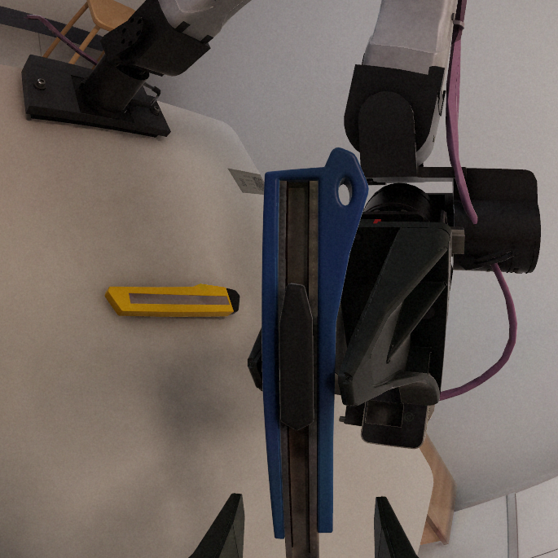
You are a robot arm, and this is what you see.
The Euclidean distance from the yellow utility knife @ (218, 303) to the blue utility knife @ (305, 393) measures twenty-eight centimetres.
The distance of the spot at pixel (78, 92) from the spot at pixel (186, 316) is about twenty-nine centimetres.
The spot at pixel (186, 316) is at a depth of thirty-three centimetres.
From the spot at pixel (216, 493) to the spot at pixel (129, 423) it is nine centimetres.
